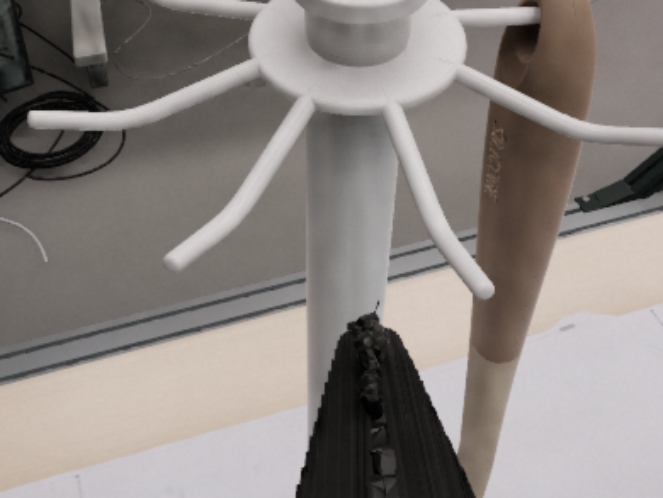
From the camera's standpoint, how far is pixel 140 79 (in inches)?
72.51

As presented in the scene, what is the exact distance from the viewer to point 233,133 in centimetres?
174.0

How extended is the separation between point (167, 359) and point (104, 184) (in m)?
1.060

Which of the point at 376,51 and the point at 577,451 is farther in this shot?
the point at 577,451

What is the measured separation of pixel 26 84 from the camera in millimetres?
1809

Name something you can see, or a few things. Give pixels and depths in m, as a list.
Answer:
- white utensil stand [320,55]: 0.160 m

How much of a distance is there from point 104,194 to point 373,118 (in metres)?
1.520

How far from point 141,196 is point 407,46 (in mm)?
1508

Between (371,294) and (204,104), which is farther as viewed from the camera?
(204,104)

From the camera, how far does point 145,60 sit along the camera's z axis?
1888 mm

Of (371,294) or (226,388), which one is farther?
(226,388)

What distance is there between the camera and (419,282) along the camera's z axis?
0.694 meters

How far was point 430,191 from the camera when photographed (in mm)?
145

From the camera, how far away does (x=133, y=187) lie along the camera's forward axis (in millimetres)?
1642

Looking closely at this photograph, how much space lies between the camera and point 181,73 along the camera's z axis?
1.859 m

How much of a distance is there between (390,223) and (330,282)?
2.0 cm

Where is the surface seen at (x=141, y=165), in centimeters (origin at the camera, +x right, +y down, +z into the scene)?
(-34.6, -15.2, 168.0)

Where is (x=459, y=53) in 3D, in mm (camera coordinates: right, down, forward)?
(23, -34, 161)
